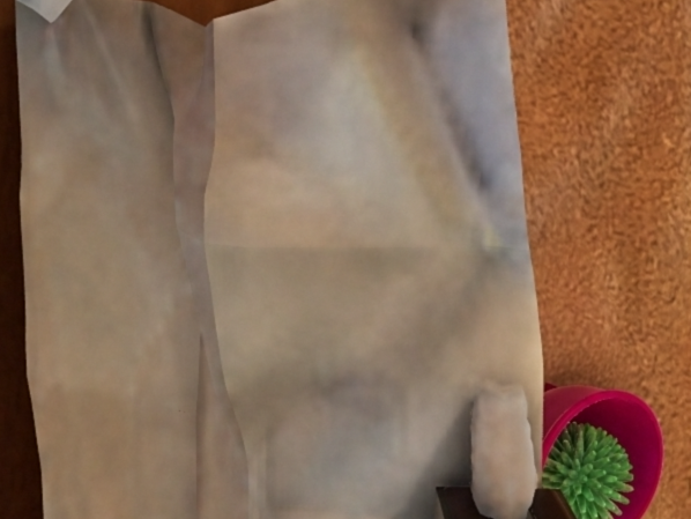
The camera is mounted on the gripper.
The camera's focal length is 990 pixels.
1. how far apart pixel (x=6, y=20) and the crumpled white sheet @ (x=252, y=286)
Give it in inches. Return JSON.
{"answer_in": 5.8}
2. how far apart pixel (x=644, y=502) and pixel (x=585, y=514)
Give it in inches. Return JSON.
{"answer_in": 1.2}
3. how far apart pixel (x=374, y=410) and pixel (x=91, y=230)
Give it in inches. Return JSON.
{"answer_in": 3.5}
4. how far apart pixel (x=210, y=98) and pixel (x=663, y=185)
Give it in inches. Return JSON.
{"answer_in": 10.4}
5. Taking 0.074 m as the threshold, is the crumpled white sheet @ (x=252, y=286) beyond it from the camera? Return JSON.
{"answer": true}
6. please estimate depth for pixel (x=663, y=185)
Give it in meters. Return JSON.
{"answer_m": 0.372}
